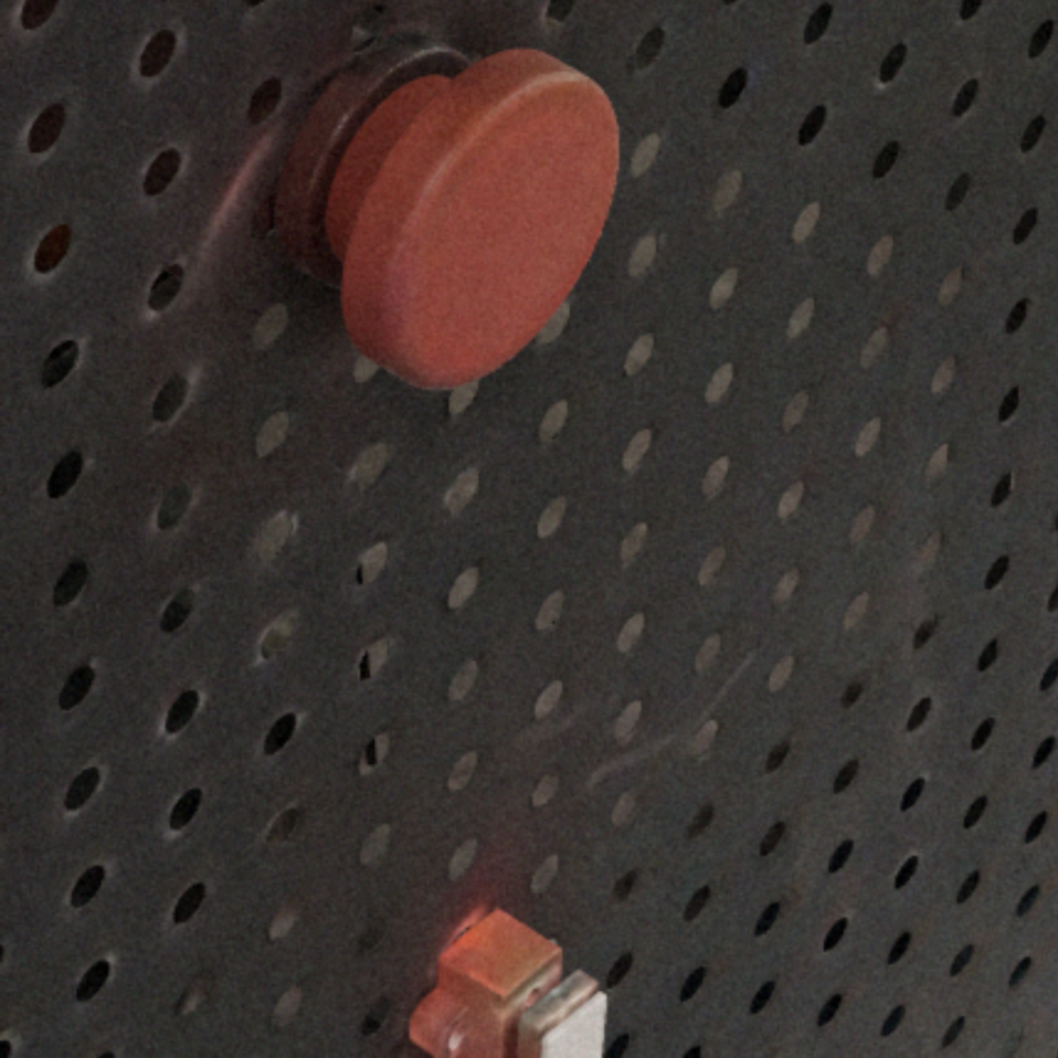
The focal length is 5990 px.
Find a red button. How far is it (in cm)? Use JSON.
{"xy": [484, 159], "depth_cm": 63.0}
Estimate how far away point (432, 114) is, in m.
0.628
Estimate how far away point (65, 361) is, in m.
1.065
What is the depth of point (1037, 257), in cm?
79.8
